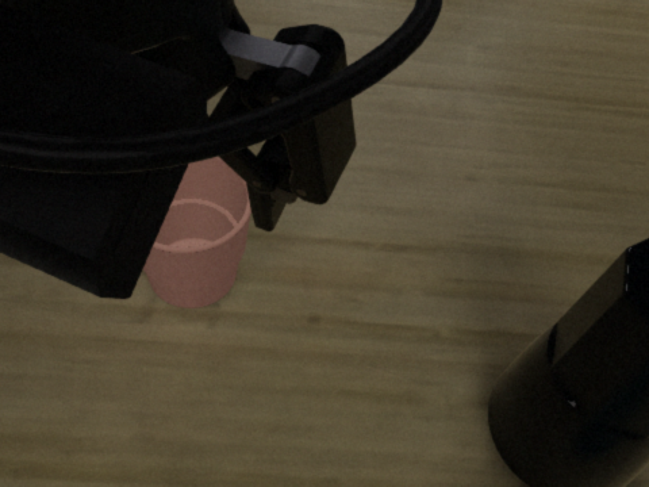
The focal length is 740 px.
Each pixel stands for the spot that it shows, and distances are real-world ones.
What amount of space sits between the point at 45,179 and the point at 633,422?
0.819 feet

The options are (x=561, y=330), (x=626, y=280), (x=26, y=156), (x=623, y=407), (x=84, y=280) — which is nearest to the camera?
(x=26, y=156)

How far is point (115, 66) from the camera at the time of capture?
12.6cm

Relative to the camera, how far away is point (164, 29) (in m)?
0.194

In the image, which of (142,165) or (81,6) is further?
(81,6)

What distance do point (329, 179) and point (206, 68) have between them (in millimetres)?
55

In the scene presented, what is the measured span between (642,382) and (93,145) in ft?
0.754

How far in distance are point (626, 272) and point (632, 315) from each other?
0.052 ft

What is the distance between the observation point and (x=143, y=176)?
123 mm

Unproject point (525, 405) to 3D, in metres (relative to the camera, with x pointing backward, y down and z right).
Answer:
(-0.326, 0.072, 0.089)

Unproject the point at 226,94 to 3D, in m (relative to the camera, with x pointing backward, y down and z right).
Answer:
(-0.257, -0.052, -0.034)

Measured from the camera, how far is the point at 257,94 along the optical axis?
0.213m

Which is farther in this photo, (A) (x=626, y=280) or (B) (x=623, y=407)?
(B) (x=623, y=407)

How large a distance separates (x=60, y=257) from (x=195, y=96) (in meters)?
0.036

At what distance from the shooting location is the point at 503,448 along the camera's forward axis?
1.147ft

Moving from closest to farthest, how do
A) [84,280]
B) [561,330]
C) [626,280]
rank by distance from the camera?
[84,280]
[626,280]
[561,330]

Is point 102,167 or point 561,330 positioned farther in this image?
point 561,330

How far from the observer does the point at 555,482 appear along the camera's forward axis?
1.092ft

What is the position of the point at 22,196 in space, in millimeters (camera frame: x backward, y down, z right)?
(-120, -8, -49)

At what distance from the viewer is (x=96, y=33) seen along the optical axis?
187 mm

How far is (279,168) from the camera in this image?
10.12 inches

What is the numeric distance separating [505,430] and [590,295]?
0.292 ft

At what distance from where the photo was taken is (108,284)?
0.126 metres
